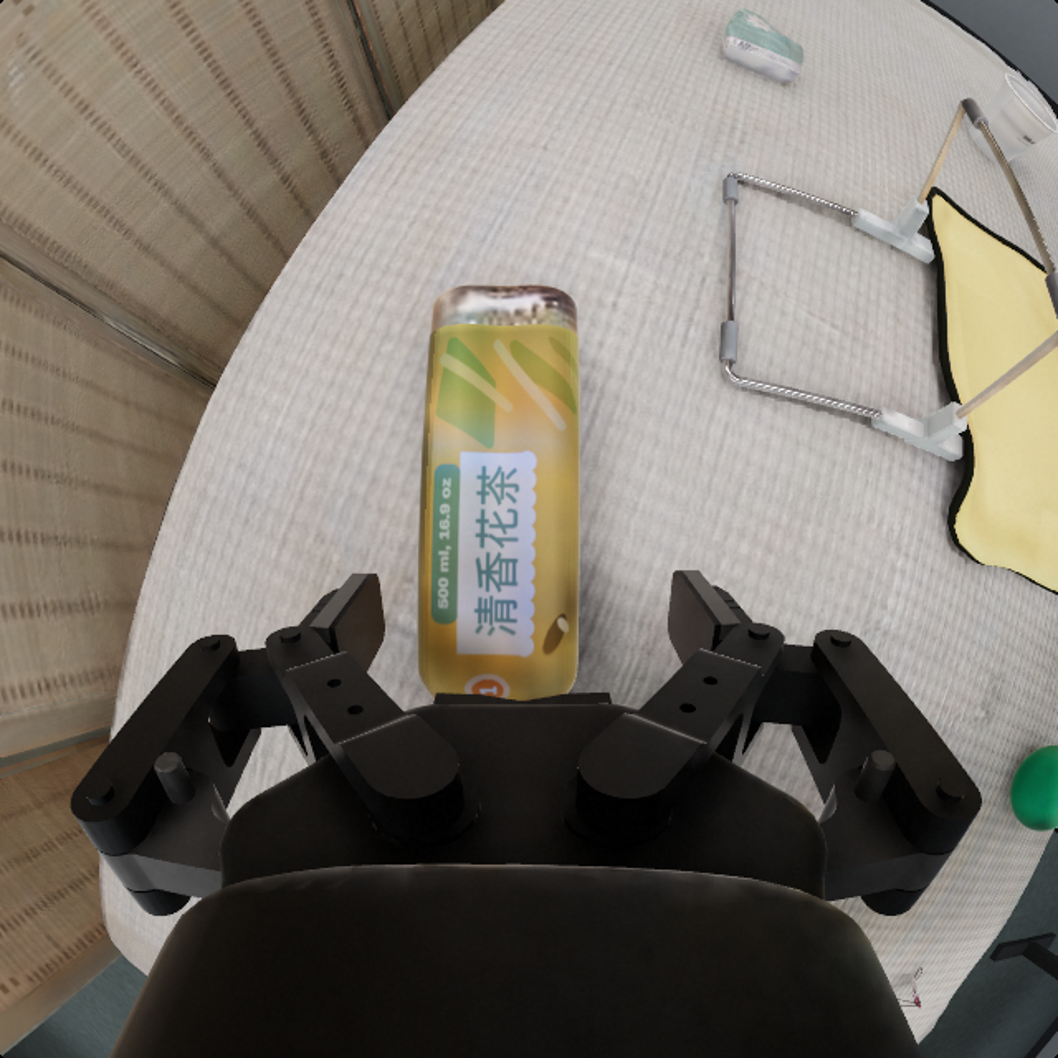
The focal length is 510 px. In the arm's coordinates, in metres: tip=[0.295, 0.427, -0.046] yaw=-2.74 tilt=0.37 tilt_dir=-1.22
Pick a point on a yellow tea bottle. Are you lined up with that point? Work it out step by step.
Yellow tea bottle: at (476, 524)
Going straight down, the gripper lands at: (525, 592)
Error right in the picture ≈ -0.017 m
Error up in the picture ≈ 0.022 m
Picture right, in the arm's axes = (cos(yaw), sin(yaw)) = (cos(-2.74), sin(-2.74)) = (-0.920, -0.391)
Picture up, in the arm's axes = (-sin(yaw), cos(yaw)) = (0.391, -0.920)
Move = error right * picture right + error up * picture up = -0.017 * (-0.920, -0.391) + 0.022 * (0.391, -0.920) = (0.024, -0.014) m
Goal = tip + move = (0.295, 0.427) + (0.024, -0.014) = (0.319, 0.413) m
Length of the move = sqrt(0.024^2 + (-0.014)^2) = 0.028 m
Lined up (within 0.02 m)? 0.028 >= 0.02, so no
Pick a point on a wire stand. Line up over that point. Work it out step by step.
Wire stand: at (939, 430)
Going straight down, the gripper lands at: (525, 592)
Error right in the picture ≈ 0.217 m
Error up in the picture ≈ 0.072 m
Picture right, in the arm's axes = (cos(yaw), sin(yaw)) = (cos(-2.74), sin(-2.74)) = (-0.920, -0.391)
Picture up, in the arm's axes = (-sin(yaw), cos(yaw)) = (0.391, -0.920)
Move = error right * picture right + error up * picture up = 0.217 * (-0.920, -0.391) + 0.072 * (0.391, -0.920) = (-0.171, -0.151) m
Goal = tip + move = (0.295, 0.427) + (-0.171, -0.151) = (0.124, 0.276) m
Length of the move = sqrt((-0.171)^2 + (-0.151)^2) = 0.228 m
Lined up before the move (within 0.02 m)? 0.228 >= 0.02, so no
